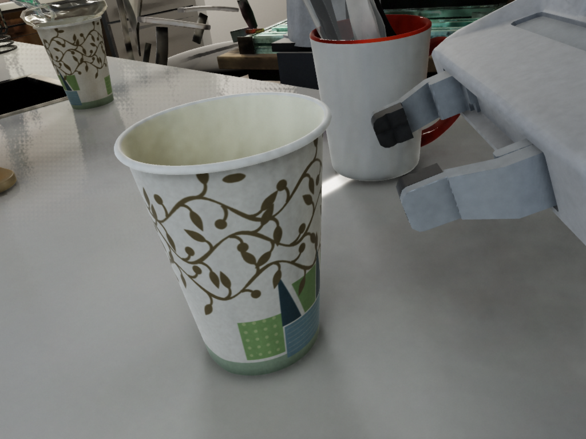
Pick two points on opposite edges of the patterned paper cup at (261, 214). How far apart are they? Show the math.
Physical size ~ 12.5 cm
Edge pixels: (206, 98), (318, 334)
Size in the image = sqrt((318 - 206)**2 + (334 - 98)**2) = 261 px
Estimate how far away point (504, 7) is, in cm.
28.0
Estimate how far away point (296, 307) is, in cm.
22.1
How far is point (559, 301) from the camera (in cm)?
25.5
